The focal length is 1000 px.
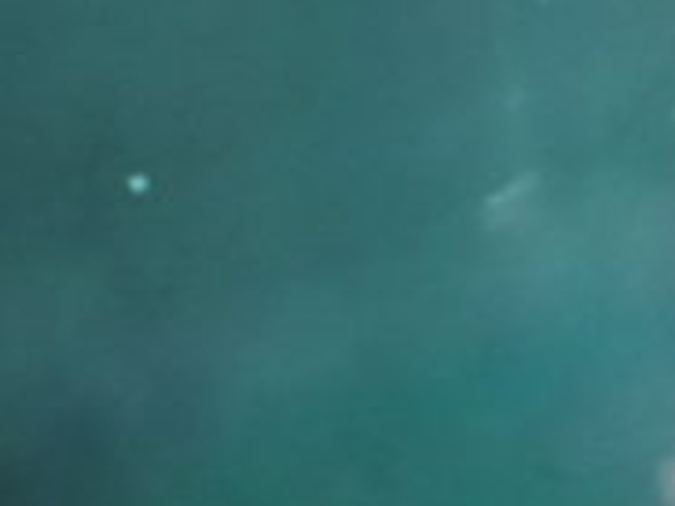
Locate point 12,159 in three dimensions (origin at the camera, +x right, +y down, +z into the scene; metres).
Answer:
(-0.110, -0.032, 0.329)

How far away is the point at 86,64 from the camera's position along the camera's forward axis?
324mm

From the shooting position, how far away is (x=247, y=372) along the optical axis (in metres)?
0.372

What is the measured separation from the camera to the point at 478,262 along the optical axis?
37.6cm

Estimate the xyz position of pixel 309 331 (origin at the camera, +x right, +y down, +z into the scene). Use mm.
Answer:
(-11, 29, 372)

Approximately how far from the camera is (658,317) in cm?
39.9

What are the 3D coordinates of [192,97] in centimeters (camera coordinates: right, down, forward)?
(-4.9, -5.2, 33.5)

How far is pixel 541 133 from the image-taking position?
365 millimetres

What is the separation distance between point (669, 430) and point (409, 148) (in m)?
0.160

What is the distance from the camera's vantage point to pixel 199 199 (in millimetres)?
347

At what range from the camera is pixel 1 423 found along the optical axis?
359 mm

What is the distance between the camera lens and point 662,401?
1.352ft

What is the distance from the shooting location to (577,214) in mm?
378
